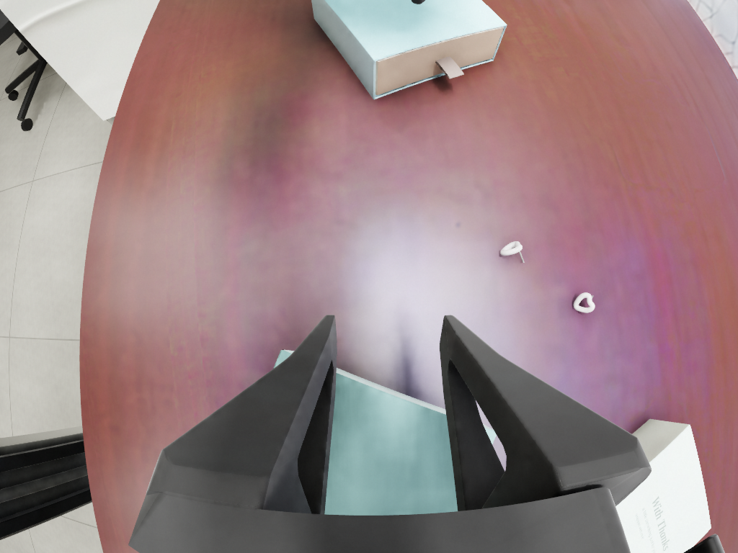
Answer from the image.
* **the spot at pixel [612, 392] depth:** 6.8 inches.
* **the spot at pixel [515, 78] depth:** 8.5 inches.
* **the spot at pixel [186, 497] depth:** 1.6 inches.
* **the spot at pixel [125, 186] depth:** 7.9 inches.
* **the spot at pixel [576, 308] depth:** 7.1 inches.
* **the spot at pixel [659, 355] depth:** 7.0 inches.
